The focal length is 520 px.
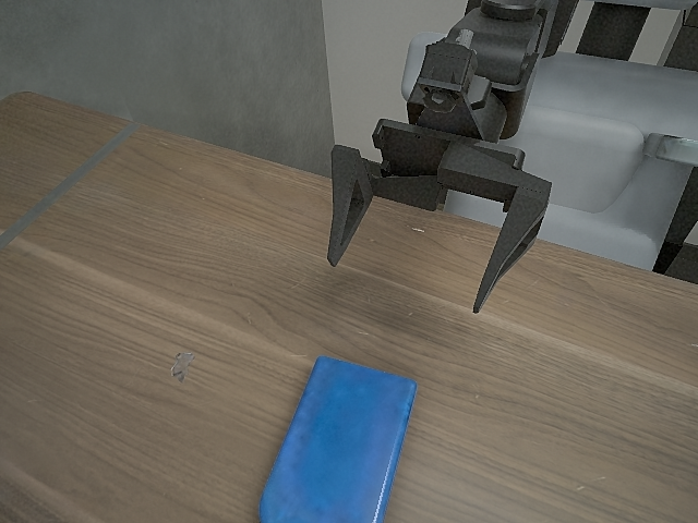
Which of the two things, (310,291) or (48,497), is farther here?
(310,291)

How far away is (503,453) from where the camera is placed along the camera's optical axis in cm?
38.5

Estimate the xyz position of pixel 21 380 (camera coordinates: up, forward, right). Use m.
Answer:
(-0.103, 0.444, -0.282)

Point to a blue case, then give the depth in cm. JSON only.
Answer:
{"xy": [339, 413], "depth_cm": 38.5}

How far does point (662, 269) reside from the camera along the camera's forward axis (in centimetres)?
90.2

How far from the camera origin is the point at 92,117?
69.2 centimetres

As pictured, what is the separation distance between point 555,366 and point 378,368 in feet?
0.480

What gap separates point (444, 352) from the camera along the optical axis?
0.441 metres

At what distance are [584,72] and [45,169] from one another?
0.693 meters

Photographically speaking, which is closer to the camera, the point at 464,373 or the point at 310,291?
the point at 464,373

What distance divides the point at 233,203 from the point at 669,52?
22.84 inches

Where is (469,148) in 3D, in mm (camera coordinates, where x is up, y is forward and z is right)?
(73, 334, 78)

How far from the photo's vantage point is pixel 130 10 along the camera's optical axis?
87.8 cm

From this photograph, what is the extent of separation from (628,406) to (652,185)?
41.2 cm

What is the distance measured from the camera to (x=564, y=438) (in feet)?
1.279

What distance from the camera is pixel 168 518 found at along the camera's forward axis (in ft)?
1.209

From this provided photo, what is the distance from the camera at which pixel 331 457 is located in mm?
365

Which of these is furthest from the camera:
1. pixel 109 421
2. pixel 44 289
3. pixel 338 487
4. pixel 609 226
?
pixel 609 226
